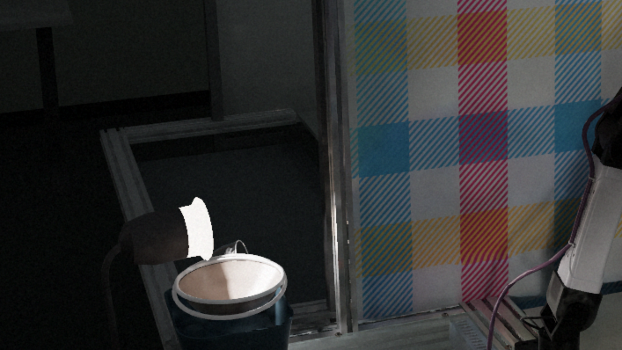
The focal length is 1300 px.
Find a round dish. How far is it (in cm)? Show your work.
Location: (202, 284)
Edge pixels: (172, 287), (286, 287)
Span in pixels = 286 − 172 = 114 px
Actual span ≈ 17.9 cm
Depth = focal length × actual span / span in pixels = 1300 × 17.9 / 114 = 204.1 cm
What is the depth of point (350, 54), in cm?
209.4
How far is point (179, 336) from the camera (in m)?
2.006
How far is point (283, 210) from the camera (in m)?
2.928
